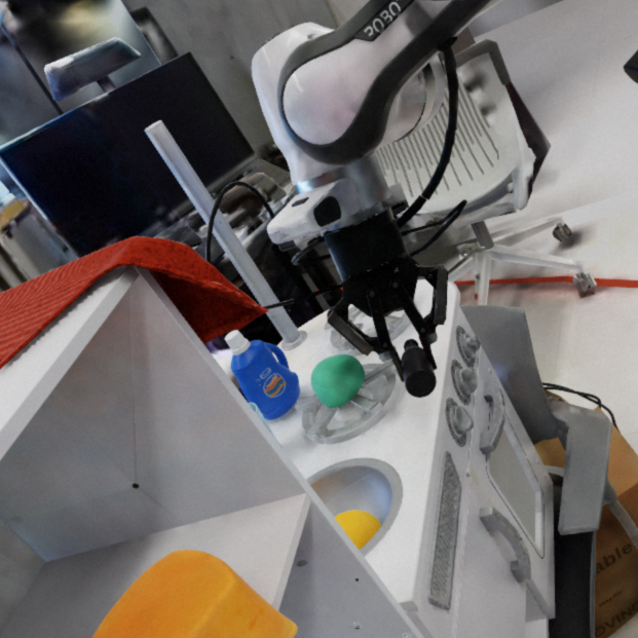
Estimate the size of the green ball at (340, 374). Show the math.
Actual size: about 6.4 cm
Edges: (318, 397), (356, 359)
Size in the image = sqrt((356 - 318)^2 + (397 - 359)^2) = 54 px
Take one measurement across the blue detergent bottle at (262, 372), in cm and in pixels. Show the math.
Actual size: about 9.9 cm
Edges: (248, 348), (287, 412)
Size in the image = sqrt((287 - 248)^2 + (412 - 348)^2) = 75 px
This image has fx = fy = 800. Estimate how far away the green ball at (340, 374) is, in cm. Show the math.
Depth = focal length * actual size / size in the image = 800 * 6.4 / 54 = 94.8 cm
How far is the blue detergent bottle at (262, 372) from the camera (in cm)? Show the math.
Depth = focal length * actual size / size in the image = 800 * 9.9 / 75 = 105.6 cm
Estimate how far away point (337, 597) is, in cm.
69.5
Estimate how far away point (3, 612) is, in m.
0.67
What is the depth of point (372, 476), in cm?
88.1
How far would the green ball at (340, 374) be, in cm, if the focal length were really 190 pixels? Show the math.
Depth = focal length * actual size / size in the image = 190 * 6.4 / 54 = 22.5 cm
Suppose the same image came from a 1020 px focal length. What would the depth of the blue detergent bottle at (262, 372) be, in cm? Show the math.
Depth = focal length * actual size / size in the image = 1020 * 9.9 / 75 = 134.6 cm
